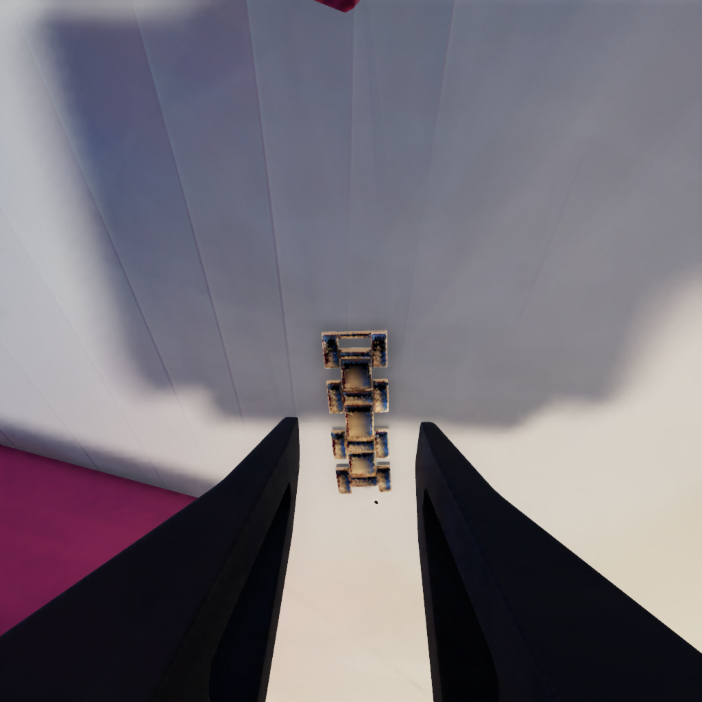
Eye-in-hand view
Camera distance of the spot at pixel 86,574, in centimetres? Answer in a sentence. Measured from the camera, the spot at pixel 86,574 is 12.6 cm away.
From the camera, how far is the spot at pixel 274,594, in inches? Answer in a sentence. Along the camera's viewing axis, the spot at pixel 274,594 is 3.6 in out.
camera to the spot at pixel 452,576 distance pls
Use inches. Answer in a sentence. The range from the camera to the spot at pixel 452,576 is 3.7 in.
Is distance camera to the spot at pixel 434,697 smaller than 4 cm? No
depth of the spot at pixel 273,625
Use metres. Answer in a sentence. Along the camera's viewing axis, the spot at pixel 273,625 is 0.093 m out.
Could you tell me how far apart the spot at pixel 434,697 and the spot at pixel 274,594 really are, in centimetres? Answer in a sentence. The straight-line distance between the spot at pixel 434,697 and the spot at pixel 274,594 is 3.4 cm.
